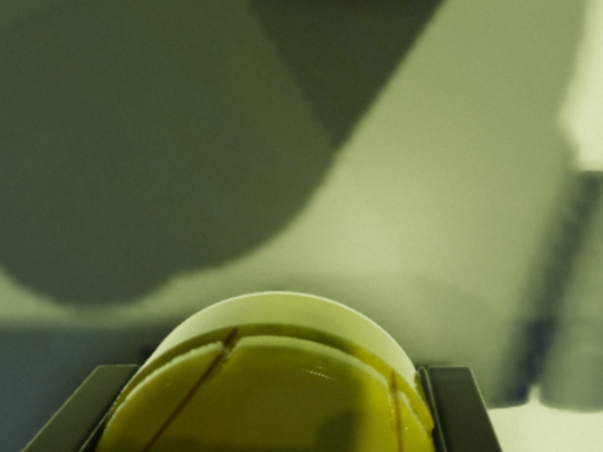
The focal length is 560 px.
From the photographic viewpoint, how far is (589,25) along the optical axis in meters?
0.069

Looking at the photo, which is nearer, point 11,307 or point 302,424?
point 302,424

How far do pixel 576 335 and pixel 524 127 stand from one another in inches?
1.25

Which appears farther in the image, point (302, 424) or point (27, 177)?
point (27, 177)

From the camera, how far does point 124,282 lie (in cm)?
8.4

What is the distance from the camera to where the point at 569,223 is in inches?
2.97

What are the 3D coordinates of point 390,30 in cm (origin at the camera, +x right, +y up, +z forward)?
(1.1, 2.5, 7.1)

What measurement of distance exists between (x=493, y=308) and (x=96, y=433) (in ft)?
0.176

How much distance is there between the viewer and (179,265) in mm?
82

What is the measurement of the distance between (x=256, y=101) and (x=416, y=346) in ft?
0.137

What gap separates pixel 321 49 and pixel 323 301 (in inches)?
1.28

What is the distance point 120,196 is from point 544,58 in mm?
60

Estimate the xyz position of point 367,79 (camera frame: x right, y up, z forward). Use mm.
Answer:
(9, 19, 73)

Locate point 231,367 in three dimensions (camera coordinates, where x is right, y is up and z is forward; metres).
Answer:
(-0.007, -0.014, 0.058)

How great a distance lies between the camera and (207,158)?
78mm

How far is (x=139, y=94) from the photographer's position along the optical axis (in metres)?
0.077

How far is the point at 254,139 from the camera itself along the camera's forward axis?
0.077 meters

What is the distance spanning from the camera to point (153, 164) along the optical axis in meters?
0.079

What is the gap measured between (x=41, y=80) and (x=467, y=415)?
0.069 meters

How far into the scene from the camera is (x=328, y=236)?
0.079 m
